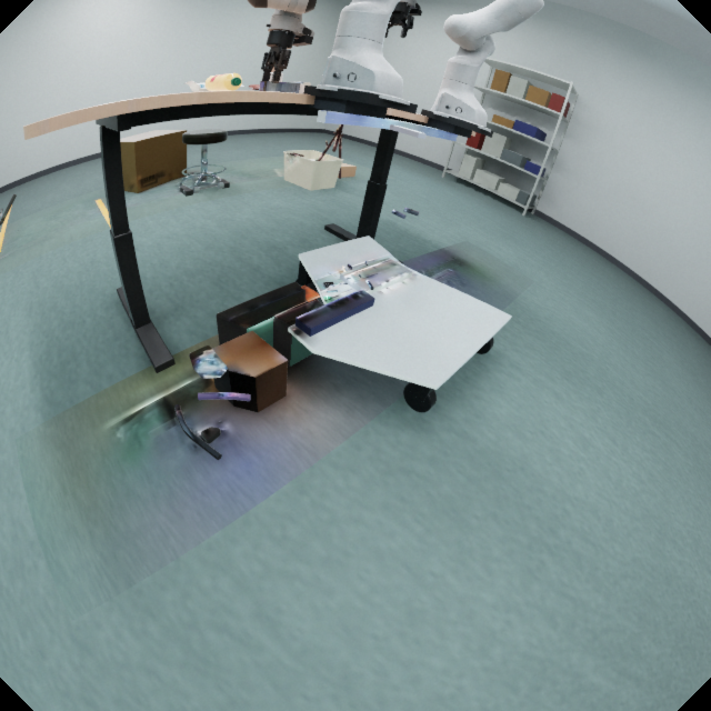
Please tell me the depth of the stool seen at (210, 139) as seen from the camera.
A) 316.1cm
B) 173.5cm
B
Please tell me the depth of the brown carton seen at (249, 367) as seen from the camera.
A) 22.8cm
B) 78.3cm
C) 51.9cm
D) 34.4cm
B
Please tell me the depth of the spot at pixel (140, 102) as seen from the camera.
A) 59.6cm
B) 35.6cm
B
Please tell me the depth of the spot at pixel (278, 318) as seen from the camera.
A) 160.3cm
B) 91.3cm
B
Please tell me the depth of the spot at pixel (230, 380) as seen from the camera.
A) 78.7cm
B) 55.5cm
A
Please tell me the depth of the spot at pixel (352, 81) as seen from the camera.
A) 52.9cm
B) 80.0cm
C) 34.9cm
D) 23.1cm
A
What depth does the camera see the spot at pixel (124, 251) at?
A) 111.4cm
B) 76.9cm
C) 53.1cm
B
